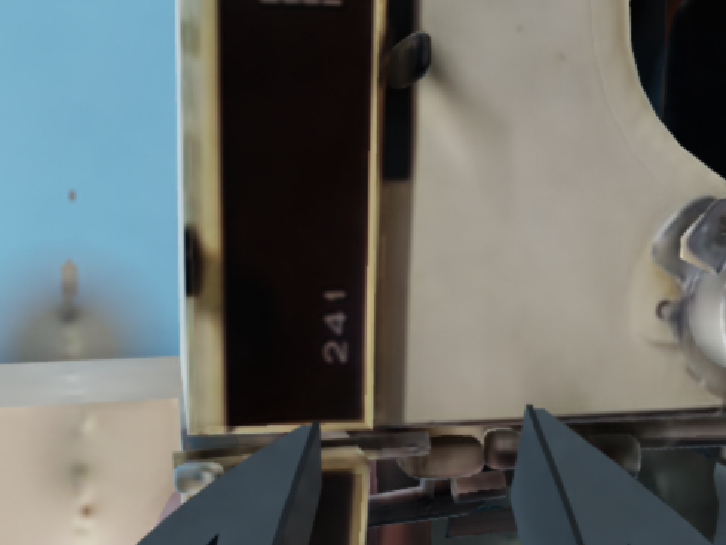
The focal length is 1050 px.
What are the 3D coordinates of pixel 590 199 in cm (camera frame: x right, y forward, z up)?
(3.5, 16.4, 1.1)

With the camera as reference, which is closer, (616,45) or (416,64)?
(416,64)

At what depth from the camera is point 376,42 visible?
5.87 inches

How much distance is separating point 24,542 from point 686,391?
353 millimetres

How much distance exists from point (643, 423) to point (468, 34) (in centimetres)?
8.6

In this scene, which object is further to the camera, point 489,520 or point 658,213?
point 489,520

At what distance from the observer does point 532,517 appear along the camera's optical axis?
104mm

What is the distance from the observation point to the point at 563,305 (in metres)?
0.164

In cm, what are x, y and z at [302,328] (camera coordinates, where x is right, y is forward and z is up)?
(-0.9, 15.0, -0.8)

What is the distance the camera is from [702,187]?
0.172 metres

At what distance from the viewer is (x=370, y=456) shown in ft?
0.558

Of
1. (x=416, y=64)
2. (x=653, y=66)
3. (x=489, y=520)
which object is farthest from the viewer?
(x=653, y=66)

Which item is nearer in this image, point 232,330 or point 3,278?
point 232,330

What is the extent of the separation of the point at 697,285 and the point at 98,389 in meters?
0.361

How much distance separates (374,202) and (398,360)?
0.024 m

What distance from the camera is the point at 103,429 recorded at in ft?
1.483

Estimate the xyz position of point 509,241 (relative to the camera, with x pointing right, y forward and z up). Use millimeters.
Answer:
(22, 160, 5)

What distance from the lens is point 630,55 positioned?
0.168 meters

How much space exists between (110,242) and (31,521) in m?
0.198

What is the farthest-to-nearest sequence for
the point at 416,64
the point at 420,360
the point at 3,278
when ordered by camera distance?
the point at 3,278 > the point at 420,360 > the point at 416,64

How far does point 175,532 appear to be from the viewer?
0.302 ft

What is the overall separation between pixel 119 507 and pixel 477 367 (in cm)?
33.1

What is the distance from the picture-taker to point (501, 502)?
659mm
